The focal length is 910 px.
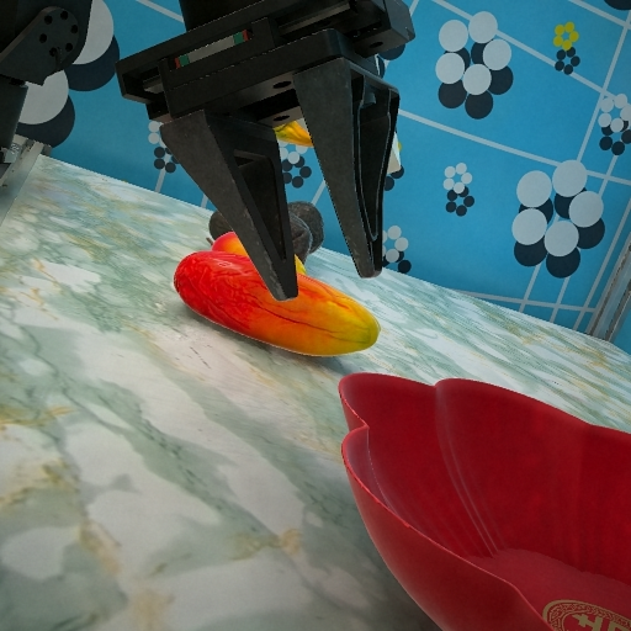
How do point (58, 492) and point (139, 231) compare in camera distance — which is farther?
point (139, 231)

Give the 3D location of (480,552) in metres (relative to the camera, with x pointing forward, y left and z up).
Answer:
(0.348, -0.063, -0.090)

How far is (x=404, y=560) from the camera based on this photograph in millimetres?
238

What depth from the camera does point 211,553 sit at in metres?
0.287

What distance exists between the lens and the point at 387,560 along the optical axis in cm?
25.1

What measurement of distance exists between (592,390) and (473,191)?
40.7cm

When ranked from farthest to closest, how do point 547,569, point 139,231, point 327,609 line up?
point 139,231 → point 547,569 → point 327,609

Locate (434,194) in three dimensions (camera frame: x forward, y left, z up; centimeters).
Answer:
(111.5, -14.5, 14.8)

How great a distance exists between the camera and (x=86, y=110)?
1002 millimetres

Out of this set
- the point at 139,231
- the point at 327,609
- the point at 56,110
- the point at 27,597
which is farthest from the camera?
the point at 56,110

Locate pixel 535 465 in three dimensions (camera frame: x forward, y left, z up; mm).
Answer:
(405, -97, -66)

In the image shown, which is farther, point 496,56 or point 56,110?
point 496,56

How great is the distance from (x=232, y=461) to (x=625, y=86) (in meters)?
0.932

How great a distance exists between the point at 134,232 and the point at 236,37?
41.8 centimetres

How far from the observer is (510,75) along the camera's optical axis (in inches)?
42.91

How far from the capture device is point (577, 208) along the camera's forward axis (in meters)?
1.160

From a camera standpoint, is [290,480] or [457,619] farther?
[290,480]

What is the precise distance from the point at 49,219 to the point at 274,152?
327mm

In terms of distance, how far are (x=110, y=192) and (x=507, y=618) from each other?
0.698m

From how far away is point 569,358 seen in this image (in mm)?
901

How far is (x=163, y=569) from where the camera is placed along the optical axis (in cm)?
26.8

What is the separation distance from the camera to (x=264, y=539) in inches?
12.15

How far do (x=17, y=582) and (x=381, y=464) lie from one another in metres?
0.146
